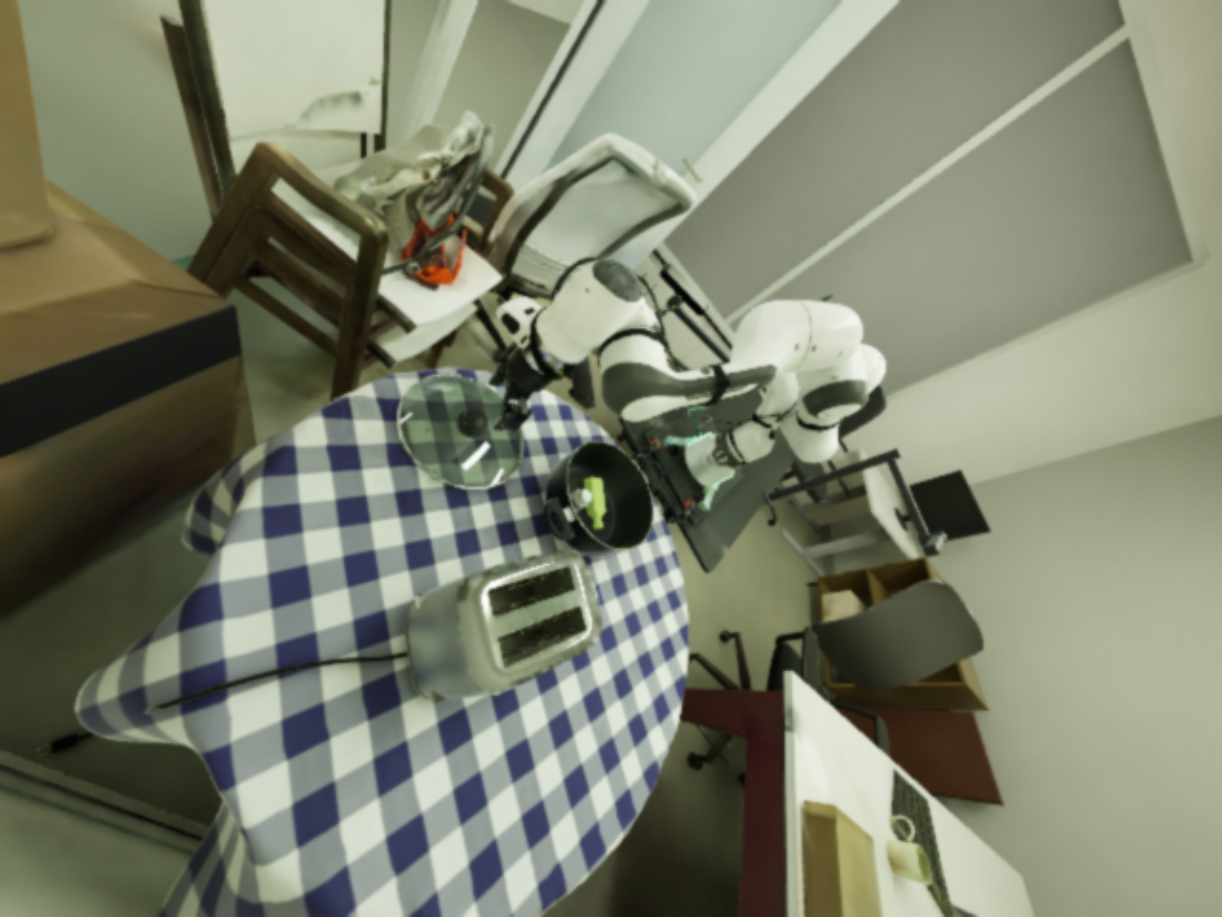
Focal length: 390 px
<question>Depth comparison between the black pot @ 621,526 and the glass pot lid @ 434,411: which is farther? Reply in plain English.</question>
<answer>Depth comparison of the black pot @ 621,526 and the glass pot lid @ 434,411: the farther is the black pot.</answer>
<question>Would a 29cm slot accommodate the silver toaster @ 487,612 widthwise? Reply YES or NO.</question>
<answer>YES</answer>
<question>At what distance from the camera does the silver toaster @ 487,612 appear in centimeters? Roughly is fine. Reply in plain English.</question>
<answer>The silver toaster @ 487,612 sits 47cm from the camera.</answer>
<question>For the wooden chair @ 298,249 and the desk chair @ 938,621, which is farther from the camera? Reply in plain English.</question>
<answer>Depth comparison of the wooden chair @ 298,249 and the desk chair @ 938,621: the farther is the desk chair.</answer>
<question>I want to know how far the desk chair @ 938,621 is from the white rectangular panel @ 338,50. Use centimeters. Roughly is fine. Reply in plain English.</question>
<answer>The real-world distance between the desk chair @ 938,621 and the white rectangular panel @ 338,50 is approximately 267cm.</answer>
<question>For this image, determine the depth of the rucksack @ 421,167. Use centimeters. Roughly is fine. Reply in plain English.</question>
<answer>The range from the camera to the rucksack @ 421,167 is 94cm.</answer>
